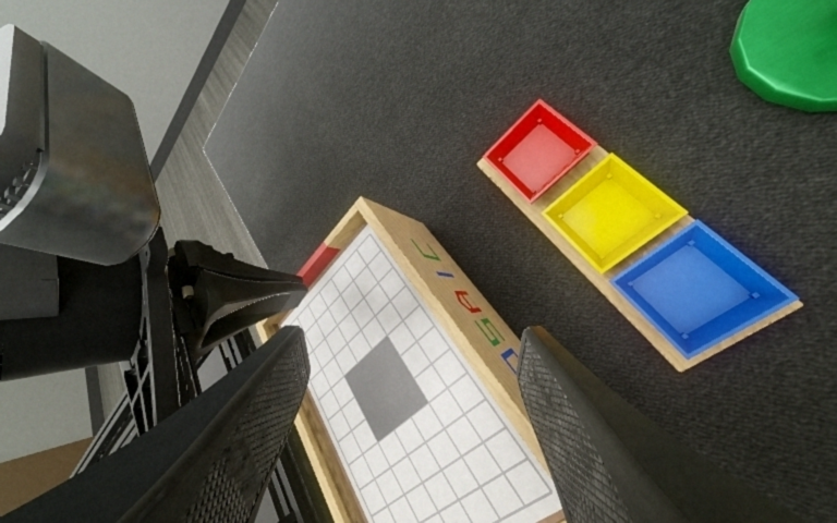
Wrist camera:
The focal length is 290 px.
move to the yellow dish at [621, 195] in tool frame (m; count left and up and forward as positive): -0.144, +0.018, +0.130
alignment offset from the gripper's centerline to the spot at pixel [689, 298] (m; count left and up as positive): -0.170, -0.034
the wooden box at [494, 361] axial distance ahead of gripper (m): 0.053
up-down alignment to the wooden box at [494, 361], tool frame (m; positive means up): -0.059
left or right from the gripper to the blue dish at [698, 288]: right
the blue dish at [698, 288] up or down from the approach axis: down
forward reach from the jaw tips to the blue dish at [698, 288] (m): 0.081
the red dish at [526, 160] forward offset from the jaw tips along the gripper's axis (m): 0.177
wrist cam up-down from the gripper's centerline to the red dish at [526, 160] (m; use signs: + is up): +0.036
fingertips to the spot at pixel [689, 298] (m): 0.191
